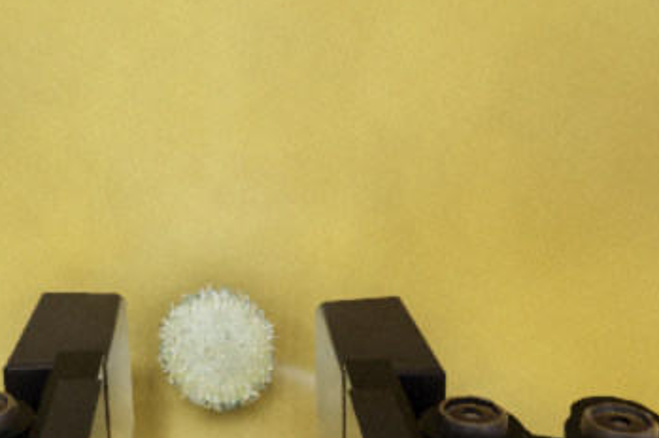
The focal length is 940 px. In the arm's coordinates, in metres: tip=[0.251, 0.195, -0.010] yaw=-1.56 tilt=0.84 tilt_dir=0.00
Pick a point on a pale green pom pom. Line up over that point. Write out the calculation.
Pale green pom pom: at (216, 348)
Spot straight below the gripper: (221, 399)
Offset right in the picture ≈ -0.001 m
Offset up in the picture ≈ 0.003 m
Picture right, in the arm's axes = (cos(yaw), sin(yaw)) = (cos(-1.56), sin(-1.56)) = (0.011, -1.000)
Picture up, in the arm's axes = (-sin(yaw), cos(yaw)) = (1.000, 0.011)
Move = offset right × picture right + offset up × picture up = -0.001 × (0.011, -1.000) + 0.003 × (1.000, 0.011) = (0.003, 0.001) m
Target = tip + move = (0.251, 0.195) + (0.003, 0.001) = (0.254, 0.196) m
Distance to move = √(0.003² + 0.001²) = 0.003 m
Lined up before the move (within 0.02 m)? 0.003 < 0.02, so yes
